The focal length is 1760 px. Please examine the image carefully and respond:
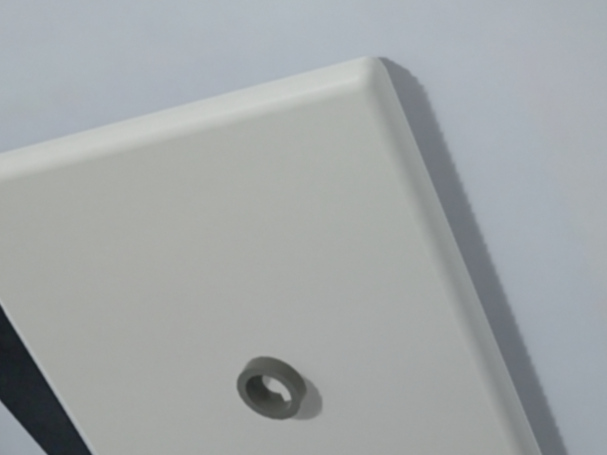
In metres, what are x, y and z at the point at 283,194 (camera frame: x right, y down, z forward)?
(-0.003, -0.004, 0.232)

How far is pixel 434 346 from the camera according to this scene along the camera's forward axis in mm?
239

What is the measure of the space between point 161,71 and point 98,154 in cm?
1.5

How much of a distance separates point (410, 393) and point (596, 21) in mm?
65

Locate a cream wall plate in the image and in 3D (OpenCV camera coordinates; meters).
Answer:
(250, 322), at (-0.007, 0.013, 0.249)

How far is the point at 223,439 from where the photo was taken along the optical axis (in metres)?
0.268

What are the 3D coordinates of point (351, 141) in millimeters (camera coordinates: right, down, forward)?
(6, -11, 222)

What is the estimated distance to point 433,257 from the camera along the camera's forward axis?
0.229 m

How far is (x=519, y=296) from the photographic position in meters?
0.235

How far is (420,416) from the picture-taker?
0.814ft

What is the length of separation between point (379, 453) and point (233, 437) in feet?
0.078

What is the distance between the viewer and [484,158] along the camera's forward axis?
22.3 centimetres

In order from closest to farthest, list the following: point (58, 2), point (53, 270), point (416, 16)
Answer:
point (416, 16) → point (58, 2) → point (53, 270)

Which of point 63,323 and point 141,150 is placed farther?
point 63,323

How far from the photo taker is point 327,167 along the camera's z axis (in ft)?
0.742

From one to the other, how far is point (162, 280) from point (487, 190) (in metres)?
0.052

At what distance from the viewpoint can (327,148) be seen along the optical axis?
0.224 m

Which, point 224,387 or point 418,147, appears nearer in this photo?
point 418,147
